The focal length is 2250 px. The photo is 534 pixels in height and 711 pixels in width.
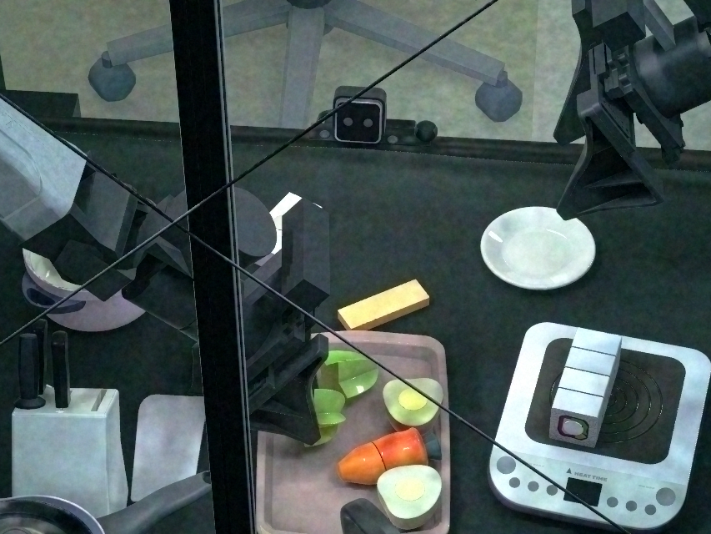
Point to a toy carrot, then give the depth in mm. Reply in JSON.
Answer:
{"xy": [416, 450], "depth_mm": 1743}

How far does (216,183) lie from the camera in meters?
1.044

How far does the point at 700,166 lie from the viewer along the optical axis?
6.621ft

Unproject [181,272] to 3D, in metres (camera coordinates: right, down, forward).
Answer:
(-0.127, 0.004, 1.647)

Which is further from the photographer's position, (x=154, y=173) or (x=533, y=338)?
(x=154, y=173)

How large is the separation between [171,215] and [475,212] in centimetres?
43.1

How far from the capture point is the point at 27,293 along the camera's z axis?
185.5 cm

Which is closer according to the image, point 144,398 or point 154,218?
point 154,218

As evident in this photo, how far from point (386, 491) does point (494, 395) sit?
15.7 cm

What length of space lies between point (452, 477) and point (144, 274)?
1.010ft

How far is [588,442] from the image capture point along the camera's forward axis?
5.724ft

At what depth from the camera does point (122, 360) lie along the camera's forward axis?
1862 mm

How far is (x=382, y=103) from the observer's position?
2011 millimetres

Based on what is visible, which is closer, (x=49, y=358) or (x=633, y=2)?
(x=633, y=2)

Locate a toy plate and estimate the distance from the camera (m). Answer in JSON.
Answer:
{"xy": [519, 252], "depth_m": 1.939}

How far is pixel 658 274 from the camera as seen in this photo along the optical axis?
6.313ft

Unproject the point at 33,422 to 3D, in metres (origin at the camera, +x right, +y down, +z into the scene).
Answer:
(-0.235, 0.113, 1.646)

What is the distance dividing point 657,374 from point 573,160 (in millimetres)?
292

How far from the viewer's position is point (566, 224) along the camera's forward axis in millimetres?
1955

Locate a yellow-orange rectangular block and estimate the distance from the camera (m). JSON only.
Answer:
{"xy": [410, 299], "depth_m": 1.893}
